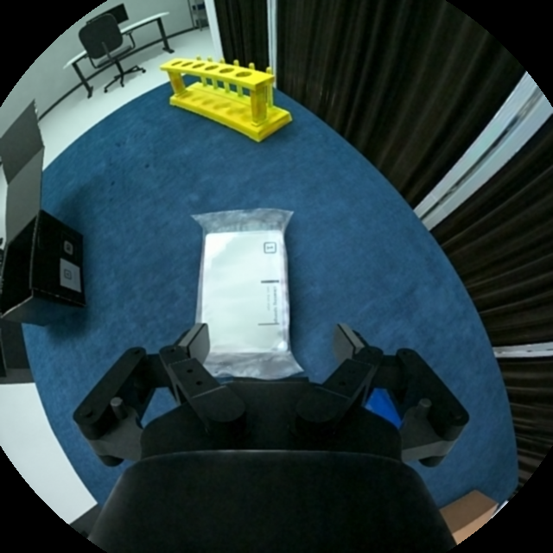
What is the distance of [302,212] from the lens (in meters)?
0.231

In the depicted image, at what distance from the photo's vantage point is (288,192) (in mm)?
238

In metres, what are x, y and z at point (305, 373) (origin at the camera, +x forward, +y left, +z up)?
(0.189, -0.026, -0.088)

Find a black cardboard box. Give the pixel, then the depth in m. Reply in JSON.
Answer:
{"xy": [51, 293], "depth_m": 0.145}

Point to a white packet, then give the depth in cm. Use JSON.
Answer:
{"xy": [249, 289], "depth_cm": 17.5}

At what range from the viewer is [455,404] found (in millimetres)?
52

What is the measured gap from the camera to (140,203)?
0.238m

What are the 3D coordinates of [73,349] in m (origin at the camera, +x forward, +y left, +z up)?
(0.187, 0.256, -0.092)

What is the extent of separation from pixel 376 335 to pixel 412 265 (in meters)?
0.090

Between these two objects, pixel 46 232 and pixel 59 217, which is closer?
pixel 46 232

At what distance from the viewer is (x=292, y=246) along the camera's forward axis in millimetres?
221

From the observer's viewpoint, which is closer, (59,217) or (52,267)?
(52,267)

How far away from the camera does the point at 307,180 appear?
0.798ft

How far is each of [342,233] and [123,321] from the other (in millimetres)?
255

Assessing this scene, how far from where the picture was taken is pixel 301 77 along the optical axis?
14.42 inches

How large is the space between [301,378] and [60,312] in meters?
0.284

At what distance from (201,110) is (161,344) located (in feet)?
1.113

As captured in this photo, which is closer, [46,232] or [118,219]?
[46,232]

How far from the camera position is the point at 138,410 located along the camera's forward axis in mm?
74

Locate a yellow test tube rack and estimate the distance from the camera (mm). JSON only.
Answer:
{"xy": [232, 109], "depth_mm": 265}
